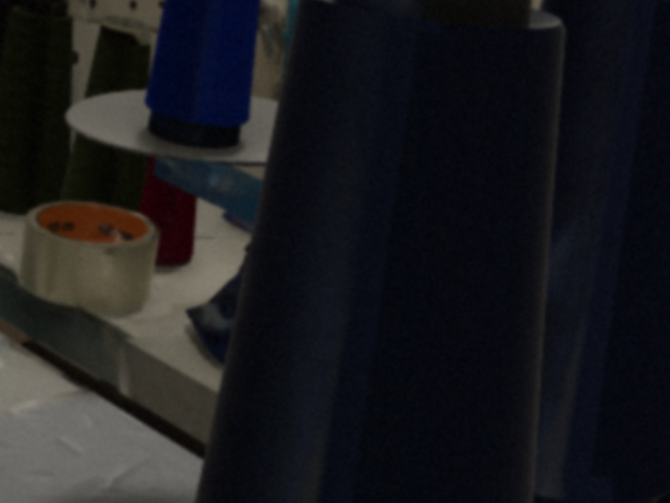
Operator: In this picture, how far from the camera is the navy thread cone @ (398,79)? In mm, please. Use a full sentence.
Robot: The distance from the camera to the navy thread cone @ (398,79) is 179 millimeters.
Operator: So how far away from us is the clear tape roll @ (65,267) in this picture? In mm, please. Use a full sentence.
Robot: The clear tape roll @ (65,267) lies at roughly 722 millimeters from the camera.
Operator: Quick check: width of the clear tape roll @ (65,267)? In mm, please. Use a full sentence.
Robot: The real-world width of the clear tape roll @ (65,267) is close to 89 millimeters.
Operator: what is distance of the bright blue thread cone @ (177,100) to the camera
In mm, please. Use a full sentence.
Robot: The camera sees the bright blue thread cone @ (177,100) at a depth of 521 millimeters.
